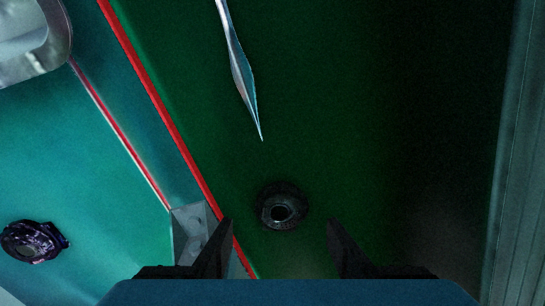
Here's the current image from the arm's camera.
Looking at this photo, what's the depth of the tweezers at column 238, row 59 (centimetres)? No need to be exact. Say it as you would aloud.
sixteen centimetres
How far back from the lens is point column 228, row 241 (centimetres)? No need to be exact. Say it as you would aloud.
sixteen centimetres
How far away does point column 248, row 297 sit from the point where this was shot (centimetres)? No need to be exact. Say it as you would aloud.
eight centimetres
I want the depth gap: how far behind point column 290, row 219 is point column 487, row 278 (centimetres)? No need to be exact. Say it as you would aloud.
five centimetres
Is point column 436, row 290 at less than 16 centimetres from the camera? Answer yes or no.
yes
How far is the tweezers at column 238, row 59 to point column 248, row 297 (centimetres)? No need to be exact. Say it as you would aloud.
fourteen centimetres
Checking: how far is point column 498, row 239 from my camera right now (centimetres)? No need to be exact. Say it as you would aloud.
twenty-three centimetres
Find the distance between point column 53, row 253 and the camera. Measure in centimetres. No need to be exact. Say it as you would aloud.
twenty-three centimetres
